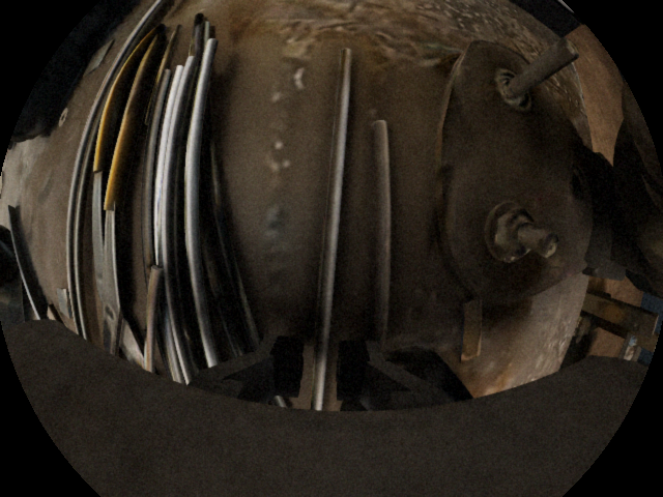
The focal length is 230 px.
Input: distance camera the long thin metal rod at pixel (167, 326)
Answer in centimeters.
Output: approx. 8.7 centimeters
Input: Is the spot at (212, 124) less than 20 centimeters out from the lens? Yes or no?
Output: yes
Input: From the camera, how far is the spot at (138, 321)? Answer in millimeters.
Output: approx. 98 millimeters
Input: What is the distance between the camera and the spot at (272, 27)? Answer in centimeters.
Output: approx. 8.2 centimeters
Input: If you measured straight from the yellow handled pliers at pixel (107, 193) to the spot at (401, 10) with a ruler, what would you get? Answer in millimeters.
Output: approx. 190 millimeters
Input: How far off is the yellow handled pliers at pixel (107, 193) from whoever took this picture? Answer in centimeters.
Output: approx. 7.7 centimeters
